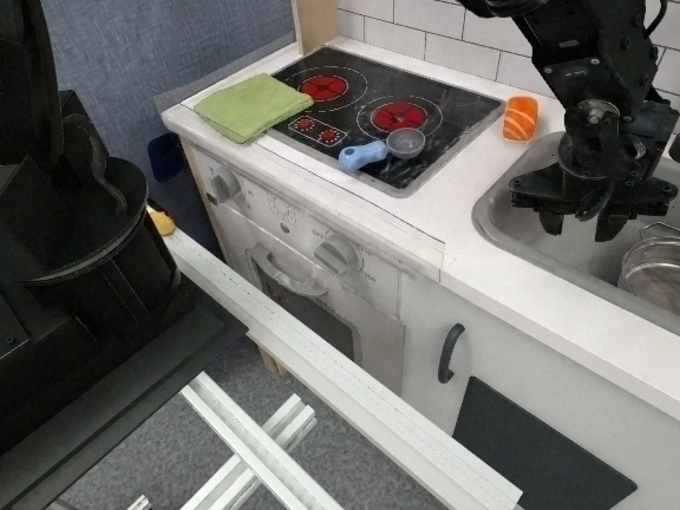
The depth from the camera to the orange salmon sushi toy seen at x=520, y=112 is 45 cm.
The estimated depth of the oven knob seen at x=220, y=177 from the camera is 53 cm.
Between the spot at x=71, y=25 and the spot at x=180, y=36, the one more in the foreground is the spot at x=71, y=25.
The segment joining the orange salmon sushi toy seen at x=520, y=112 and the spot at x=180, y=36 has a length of 45 cm.
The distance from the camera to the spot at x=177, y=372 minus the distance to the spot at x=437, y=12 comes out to -23 cm.
